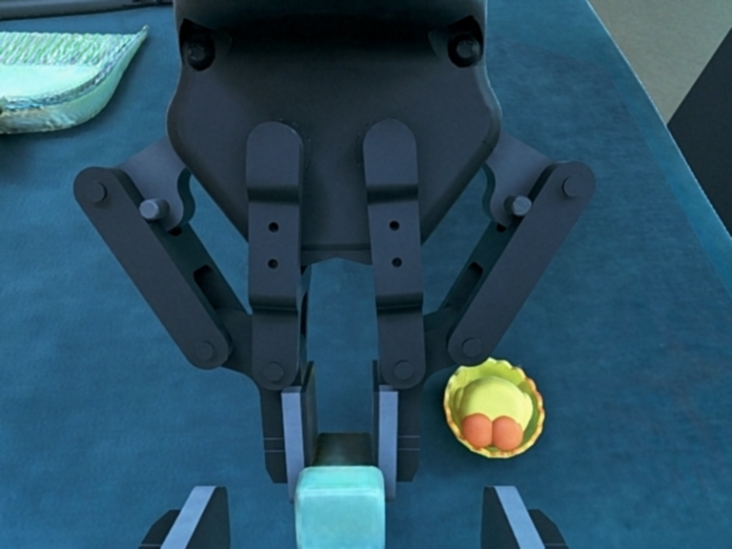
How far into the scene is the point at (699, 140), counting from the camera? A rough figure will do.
0.48m
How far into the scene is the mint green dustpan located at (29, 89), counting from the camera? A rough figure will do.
0.34m
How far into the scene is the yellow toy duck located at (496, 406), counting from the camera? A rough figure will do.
0.21m
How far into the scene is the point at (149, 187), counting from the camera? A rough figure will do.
0.12m
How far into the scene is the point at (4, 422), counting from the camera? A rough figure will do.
0.23m
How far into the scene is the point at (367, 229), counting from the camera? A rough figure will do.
0.12m
